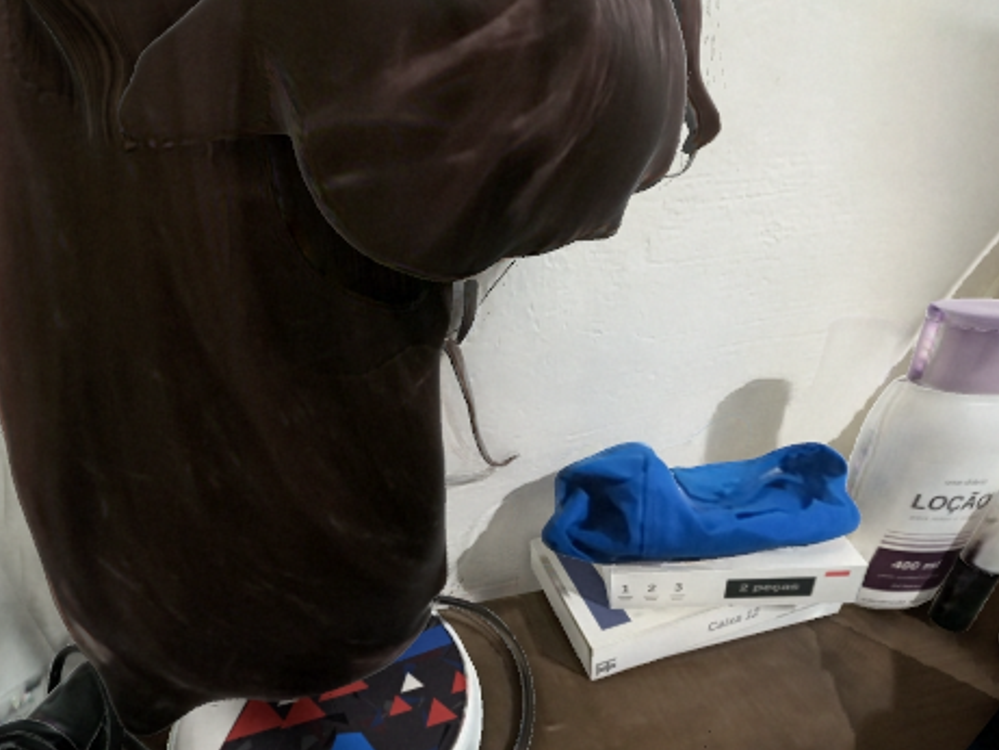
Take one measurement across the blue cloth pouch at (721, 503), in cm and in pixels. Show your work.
Real span ≈ 15.6 cm
Edge pixels: (555, 503), (855, 503)
Span in pixels = 855 - 555 = 300 px
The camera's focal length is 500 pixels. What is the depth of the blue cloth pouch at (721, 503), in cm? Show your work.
Distance = focal length · real span / span in pixels = 500 · 15.6 / 300 = 26.0 cm
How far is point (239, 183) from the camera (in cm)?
12.4
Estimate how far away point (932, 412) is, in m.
0.260
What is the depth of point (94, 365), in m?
0.139
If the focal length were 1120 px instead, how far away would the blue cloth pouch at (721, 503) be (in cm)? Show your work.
Distance = focal length · real span / span in pixels = 1120 · 15.6 / 300 = 58.2 cm
